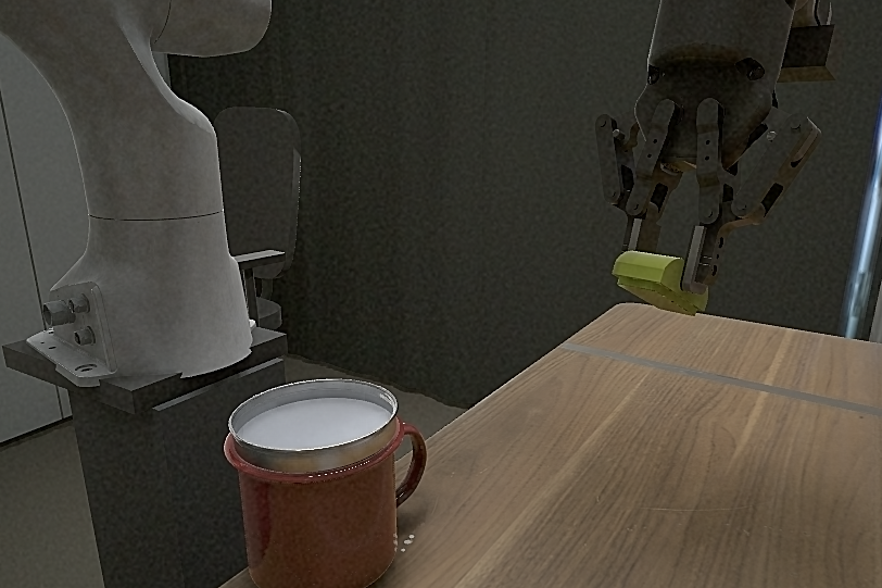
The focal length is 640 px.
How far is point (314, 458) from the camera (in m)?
0.305
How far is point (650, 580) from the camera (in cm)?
35.8
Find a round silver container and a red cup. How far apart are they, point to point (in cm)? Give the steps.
Round silver container: pixel (307, 410), depth: about 37.0 cm
Red cup: pixel (354, 540), depth: about 33.0 cm
Gap across the image: about 7.1 cm
Depth gap = 37.0 - 33.0 = 4.0 cm
Straight-line distance = sqrt(gap across the image^2 + depth gap^2) = sqrt(7.1^2 + 4.0^2) = 8.1 cm
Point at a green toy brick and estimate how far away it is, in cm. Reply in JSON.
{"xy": [639, 269], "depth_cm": 36.0}
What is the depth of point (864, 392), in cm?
61.6
